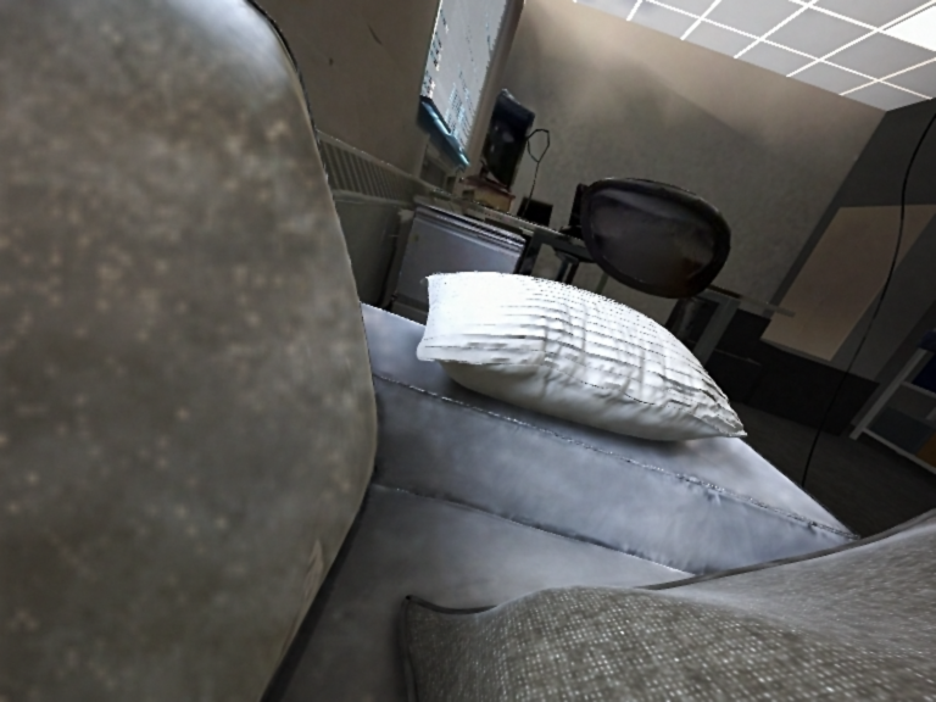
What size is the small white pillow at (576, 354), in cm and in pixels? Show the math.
Real size ~ 37.9 cm
Opposite edges: (429, 314), (726, 395)
Size in pixels = sqrt((726 - 429)**2 + (395 - 314)**2) = 308 px
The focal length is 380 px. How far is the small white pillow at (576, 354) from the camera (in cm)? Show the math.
Depth = focal length * real size / size in pixels = 380 * 37.9 / 308 = 46.8 cm
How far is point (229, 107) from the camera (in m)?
0.200
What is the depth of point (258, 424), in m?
0.193
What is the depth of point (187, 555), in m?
0.151
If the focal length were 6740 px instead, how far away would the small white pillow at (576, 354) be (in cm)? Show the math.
Depth = focal length * real size / size in pixels = 6740 * 37.9 / 308 = 829.4 cm
